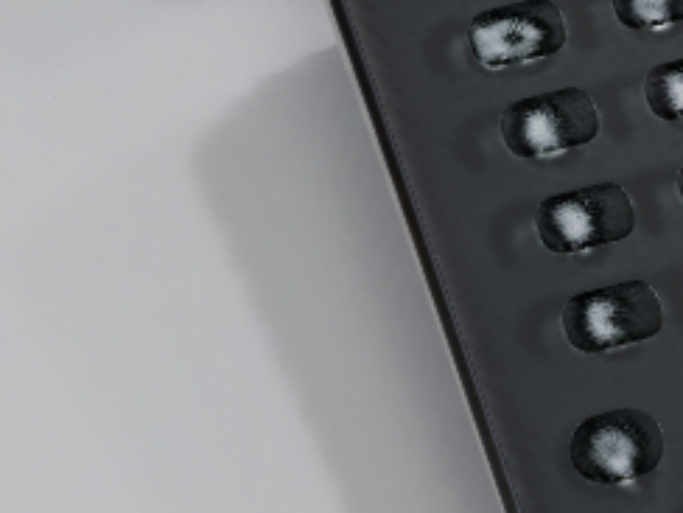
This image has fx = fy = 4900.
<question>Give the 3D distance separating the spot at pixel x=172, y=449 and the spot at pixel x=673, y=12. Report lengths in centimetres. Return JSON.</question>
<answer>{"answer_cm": 5.9}</answer>
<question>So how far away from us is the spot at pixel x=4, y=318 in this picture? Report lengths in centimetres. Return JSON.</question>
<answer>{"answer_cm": 44.4}</answer>
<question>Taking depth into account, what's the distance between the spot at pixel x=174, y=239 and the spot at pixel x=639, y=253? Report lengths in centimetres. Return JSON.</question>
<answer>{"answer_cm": 5.0}</answer>
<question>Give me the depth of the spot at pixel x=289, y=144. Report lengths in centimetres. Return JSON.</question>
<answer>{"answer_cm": 45.2}</answer>
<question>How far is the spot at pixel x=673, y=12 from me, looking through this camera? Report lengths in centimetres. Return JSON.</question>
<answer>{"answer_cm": 42.7}</answer>
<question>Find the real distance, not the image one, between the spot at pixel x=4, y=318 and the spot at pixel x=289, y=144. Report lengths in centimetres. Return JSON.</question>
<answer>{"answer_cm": 3.1}</answer>
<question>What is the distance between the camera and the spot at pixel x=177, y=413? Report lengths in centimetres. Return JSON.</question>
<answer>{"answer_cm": 43.7}</answer>
